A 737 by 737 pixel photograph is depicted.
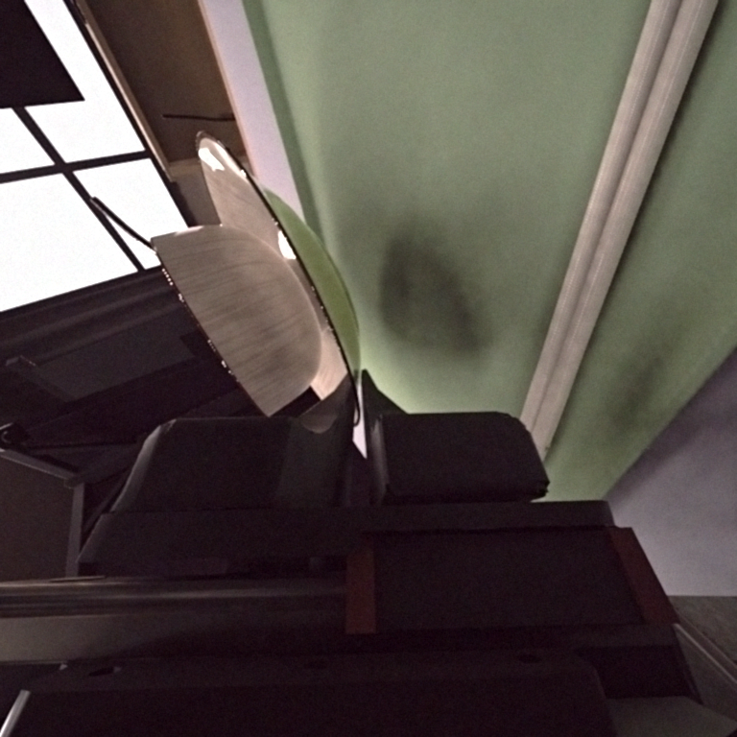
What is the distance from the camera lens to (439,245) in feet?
0.438

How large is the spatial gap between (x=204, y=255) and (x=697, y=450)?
0.650 feet

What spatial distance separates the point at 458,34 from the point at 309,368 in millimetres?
141

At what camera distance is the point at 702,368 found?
0.066 metres

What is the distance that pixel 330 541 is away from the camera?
0.027 metres

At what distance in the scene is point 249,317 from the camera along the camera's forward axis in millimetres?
116

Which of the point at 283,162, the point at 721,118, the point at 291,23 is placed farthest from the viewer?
the point at 283,162

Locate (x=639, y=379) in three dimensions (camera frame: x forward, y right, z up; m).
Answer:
(0.087, 0.091, -0.004)

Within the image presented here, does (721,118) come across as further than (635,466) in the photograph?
No

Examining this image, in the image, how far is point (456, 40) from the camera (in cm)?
8.7

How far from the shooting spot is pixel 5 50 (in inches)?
32.66

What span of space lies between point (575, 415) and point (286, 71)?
272 millimetres

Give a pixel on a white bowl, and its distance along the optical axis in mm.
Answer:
[251, 304], 117 mm

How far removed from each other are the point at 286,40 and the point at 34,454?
68.18 inches

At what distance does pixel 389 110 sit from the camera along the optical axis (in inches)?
4.80

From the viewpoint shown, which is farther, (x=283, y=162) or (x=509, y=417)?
(x=283, y=162)

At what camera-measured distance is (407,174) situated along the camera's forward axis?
0.130m

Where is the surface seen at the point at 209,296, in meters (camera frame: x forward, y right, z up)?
(0.110, -0.067, 0.031)

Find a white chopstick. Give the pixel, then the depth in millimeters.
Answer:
[630, 106], 60 millimeters
